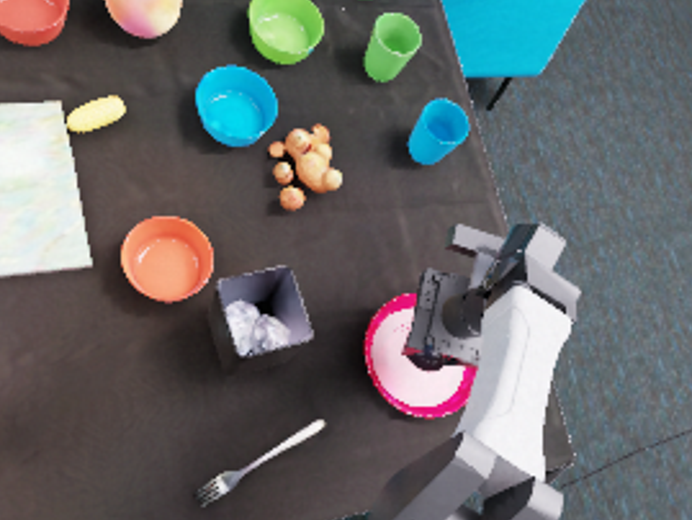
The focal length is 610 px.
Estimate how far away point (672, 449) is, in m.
1.674
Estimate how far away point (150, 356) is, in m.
0.815
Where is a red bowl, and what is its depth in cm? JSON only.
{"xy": [21, 14], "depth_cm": 87.9}
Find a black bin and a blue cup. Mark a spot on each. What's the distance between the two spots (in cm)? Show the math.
Black bin: at (279, 281), depth ≈ 79.9 cm
Blue cup: at (441, 130), depth ≈ 98.8 cm
Offset across the image ≈ 36.4 cm
Depth offset = 98.8 − 79.9 = 18.9 cm
Distance = √(offset across the image² + depth offset²) = √(36.4² + 18.9²) = 41.0 cm
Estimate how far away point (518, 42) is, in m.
1.492
